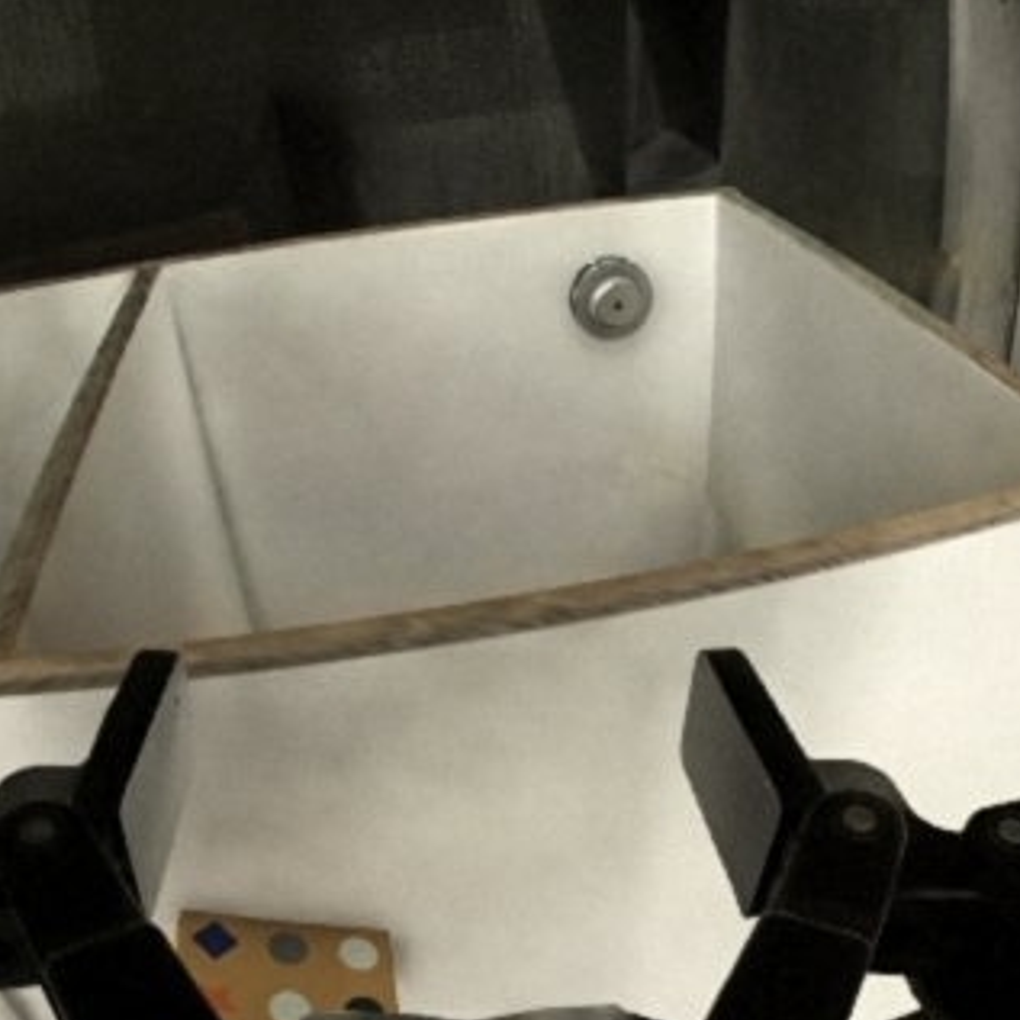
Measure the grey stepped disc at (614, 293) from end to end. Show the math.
Real size ≈ 4.4 cm
Edges: (581, 327), (640, 268)
Size in the image = √((640 - 581)² + (327 - 268)²) = 83 px
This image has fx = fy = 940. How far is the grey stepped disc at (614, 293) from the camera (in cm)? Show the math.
Distance from the camera = focal length × real size / size in the image = 940 × 4.4 / 83 = 49.8 cm
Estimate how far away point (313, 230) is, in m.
1.004
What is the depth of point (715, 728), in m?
0.124
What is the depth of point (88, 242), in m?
0.469
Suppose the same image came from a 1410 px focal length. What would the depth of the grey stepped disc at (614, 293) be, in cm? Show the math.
Distance from the camera = focal length × real size / size in the image = 1410 × 4.4 / 83 = 74.7 cm
